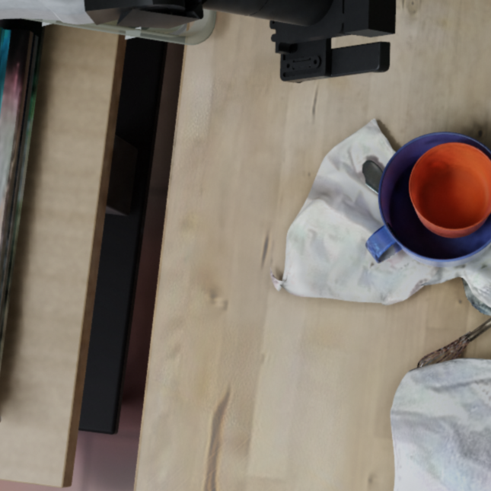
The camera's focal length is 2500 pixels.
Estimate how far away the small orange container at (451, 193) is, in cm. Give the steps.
Physical size: about 7.6 cm
Edge pixels: (420, 221), (487, 155)
Size in the image = sqrt((487 - 420)^2 + (221 - 155)^2) = 94 px
Distance = focal length * physical size / size in the image = 2500 * 7.6 / 94 = 202.1 cm
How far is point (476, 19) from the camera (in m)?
2.086
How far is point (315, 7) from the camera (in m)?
1.761
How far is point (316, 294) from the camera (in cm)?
206.8
